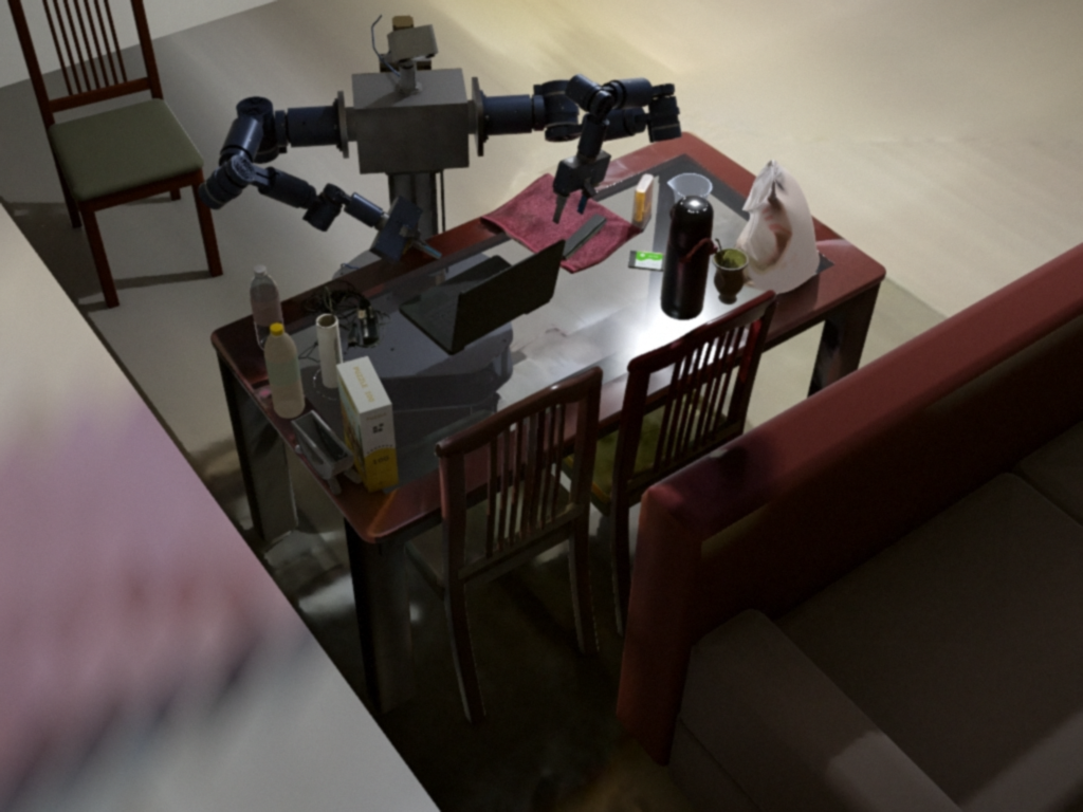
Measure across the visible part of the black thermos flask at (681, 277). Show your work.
Actual size ≈ 11.1 cm
Edge pixels: (663, 274), (706, 281)
Size in pixels = √((706 − 663)² + (281 − 274)²) = 44 px
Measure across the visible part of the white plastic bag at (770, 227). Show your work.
Actual size ≈ 31.1 cm
Edge pixels: (755, 178), (790, 290)
Size in pixels = √((790 − 755)² + (290 − 178)²) = 117 px
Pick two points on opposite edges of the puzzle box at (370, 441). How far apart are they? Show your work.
Actual size ≈ 31.1 cm
Edge pixels: (360, 358), (377, 490)
Size in pixels = √((377 − 360)² + (490 − 358)²) = 133 px
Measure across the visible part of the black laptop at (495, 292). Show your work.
Actual size ≈ 40.3 cm
Edge pixels: (422, 332), (561, 258)
Size in pixels = √((561 − 422)² + (332 − 258)²) = 157 px
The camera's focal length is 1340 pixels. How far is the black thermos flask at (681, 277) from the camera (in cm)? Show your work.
Depth = focal length × actual size ÷ size in pixels = 1340 × 11.1 ÷ 44 = 338.0 cm
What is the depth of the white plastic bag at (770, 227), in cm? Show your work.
Depth = focal length × actual size ÷ size in pixels = 1340 × 31.1 ÷ 117 = 356.2 cm
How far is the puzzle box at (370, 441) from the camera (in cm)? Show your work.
Depth = focal length × actual size ÷ size in pixels = 1340 × 31.1 ÷ 133 = 313.3 cm
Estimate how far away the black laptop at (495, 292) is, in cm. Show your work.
Depth = focal length × actual size ÷ size in pixels = 1340 × 40.3 ÷ 157 = 344.0 cm
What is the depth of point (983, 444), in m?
3.430
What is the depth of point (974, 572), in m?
3.382
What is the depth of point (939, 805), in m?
2.762
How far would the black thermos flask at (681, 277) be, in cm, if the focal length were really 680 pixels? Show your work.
Depth = focal length × actual size ÷ size in pixels = 680 × 11.1 ÷ 44 = 171.5 cm
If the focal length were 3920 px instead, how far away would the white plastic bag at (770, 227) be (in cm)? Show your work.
Depth = focal length × actual size ÷ size in pixels = 3920 × 31.1 ÷ 117 = 1042.0 cm
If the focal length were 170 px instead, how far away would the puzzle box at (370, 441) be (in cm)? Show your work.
Depth = focal length × actual size ÷ size in pixels = 170 × 31.1 ÷ 133 = 39.8 cm
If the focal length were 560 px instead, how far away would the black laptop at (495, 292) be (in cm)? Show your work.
Depth = focal length × actual size ÷ size in pixels = 560 × 40.3 ÷ 157 = 143.7 cm
